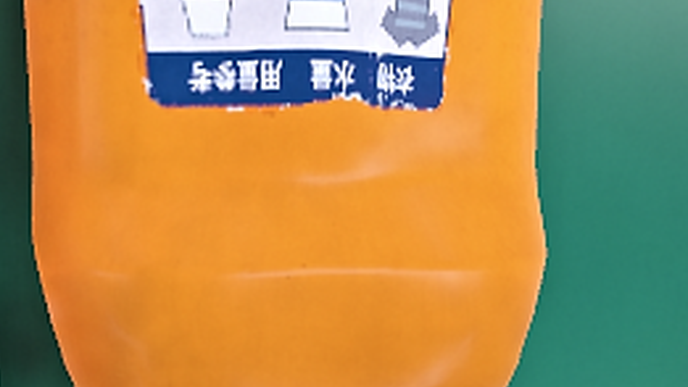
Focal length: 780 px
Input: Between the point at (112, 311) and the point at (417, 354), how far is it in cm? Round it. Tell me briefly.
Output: Just about 4 centimeters.
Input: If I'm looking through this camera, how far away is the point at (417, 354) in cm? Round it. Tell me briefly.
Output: The camera is 11 centimeters from the point at (417, 354).
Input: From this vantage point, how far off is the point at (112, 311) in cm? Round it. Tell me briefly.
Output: About 10 centimeters.
